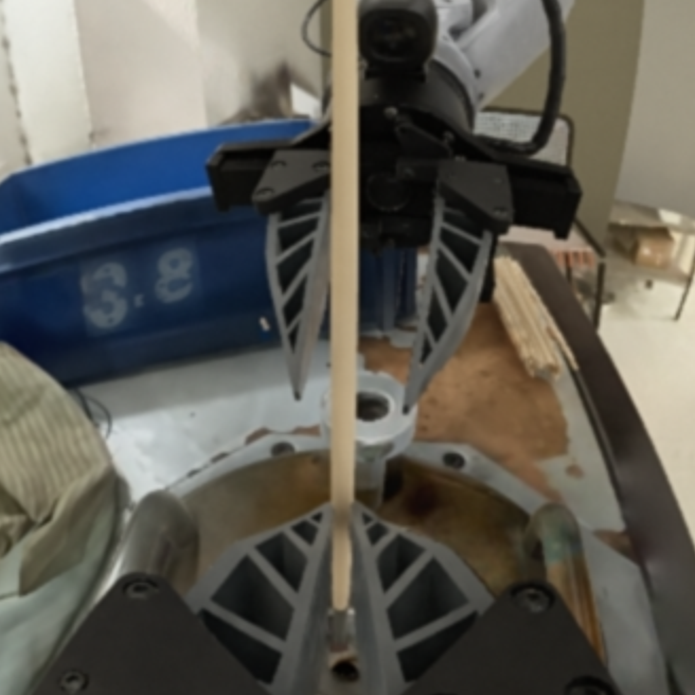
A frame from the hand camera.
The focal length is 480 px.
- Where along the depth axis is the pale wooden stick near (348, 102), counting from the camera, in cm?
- 6.3 centimetres.
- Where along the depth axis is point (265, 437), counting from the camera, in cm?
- 30.0 centimetres.
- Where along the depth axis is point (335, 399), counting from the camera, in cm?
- 9.1 centimetres.
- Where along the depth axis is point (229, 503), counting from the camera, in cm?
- 21.8 centimetres.
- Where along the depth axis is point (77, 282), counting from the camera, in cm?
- 30.6 centimetres.
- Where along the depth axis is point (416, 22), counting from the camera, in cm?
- 13.3 centimetres.
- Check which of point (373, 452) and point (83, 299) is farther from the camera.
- Point (83, 299).
